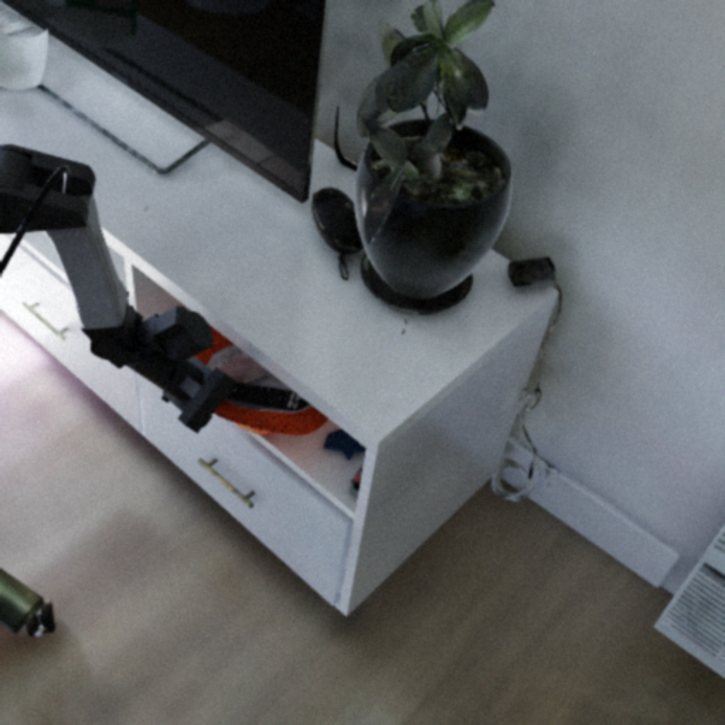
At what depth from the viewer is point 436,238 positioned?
1320 millimetres

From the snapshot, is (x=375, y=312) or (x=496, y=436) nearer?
(x=375, y=312)

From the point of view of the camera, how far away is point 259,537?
1.742 metres

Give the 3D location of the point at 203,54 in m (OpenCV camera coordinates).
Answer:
(-0.263, -0.509, 1.566)

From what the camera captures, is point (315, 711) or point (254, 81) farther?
point (315, 711)

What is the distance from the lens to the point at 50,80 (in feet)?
5.948

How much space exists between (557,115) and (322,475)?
0.673 m

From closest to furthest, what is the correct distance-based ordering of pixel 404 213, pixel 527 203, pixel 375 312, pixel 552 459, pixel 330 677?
1. pixel 404 213
2. pixel 375 312
3. pixel 527 203
4. pixel 330 677
5. pixel 552 459

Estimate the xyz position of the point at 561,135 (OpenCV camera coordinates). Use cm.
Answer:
(31.2, -35.6, 148.4)

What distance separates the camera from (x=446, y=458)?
5.247 feet

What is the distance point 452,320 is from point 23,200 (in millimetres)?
676

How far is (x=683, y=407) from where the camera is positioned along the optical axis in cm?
161.7

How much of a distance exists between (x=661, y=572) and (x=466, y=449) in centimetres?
52.1

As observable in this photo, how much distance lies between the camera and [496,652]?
177.2 cm

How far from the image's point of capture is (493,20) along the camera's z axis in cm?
145.4

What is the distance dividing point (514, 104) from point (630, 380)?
521 millimetres

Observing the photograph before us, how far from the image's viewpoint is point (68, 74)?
6.011 feet
